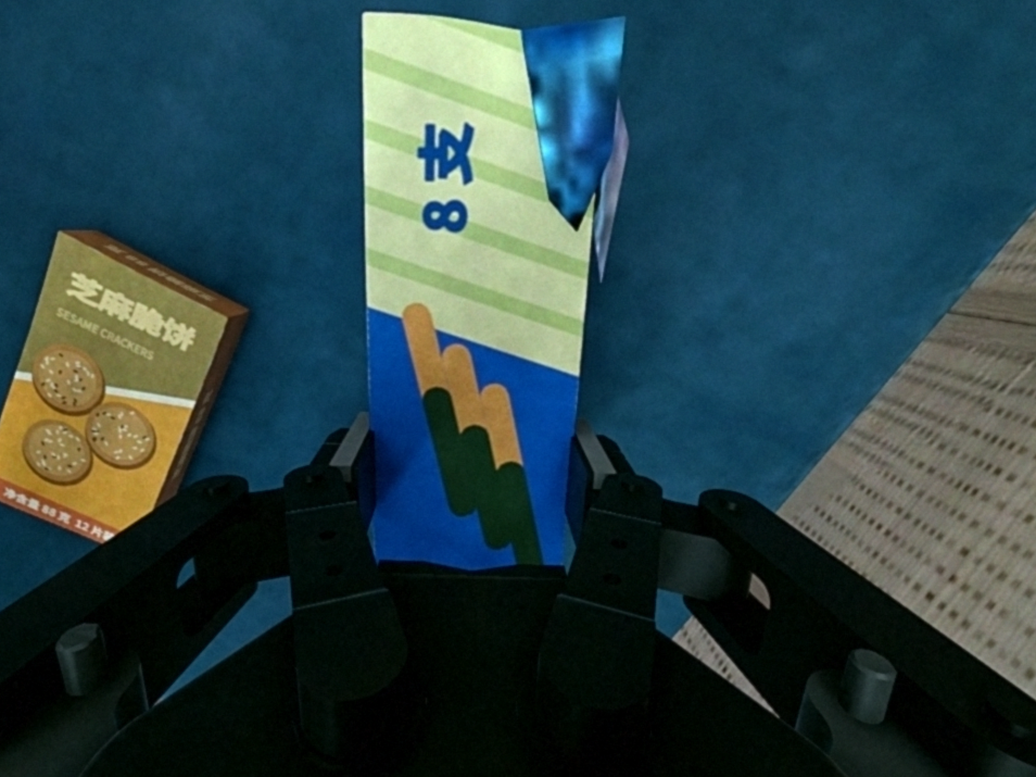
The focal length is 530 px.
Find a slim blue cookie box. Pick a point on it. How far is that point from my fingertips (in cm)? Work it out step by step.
Where the fingertips would meet: pixel (471, 451), depth ≈ 15.4 cm
Slim blue cookie box: pixel (501, 188), depth ≈ 12.1 cm
Forward = object depth − fingertip depth = 12.1 − 15.4 = -3.3 cm
Right of the fingertips ≈ 0.6 cm
Down from the fingertips ≈ -6.5 cm
Distance = √(forward² + right² + down²) = √((-3.3)² + 0.6² + (-6.5)²) = 7.3 cm
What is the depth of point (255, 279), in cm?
27.1
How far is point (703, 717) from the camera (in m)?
0.061
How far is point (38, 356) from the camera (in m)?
0.257
